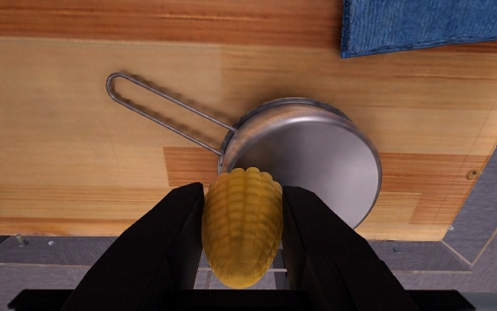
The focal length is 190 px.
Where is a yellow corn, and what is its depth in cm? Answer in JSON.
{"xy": [249, 233], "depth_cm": 5.6}
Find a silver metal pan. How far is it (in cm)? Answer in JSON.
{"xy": [299, 127], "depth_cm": 9.0}
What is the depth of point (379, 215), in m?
0.148
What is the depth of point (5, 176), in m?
0.133
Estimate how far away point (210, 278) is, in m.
0.757
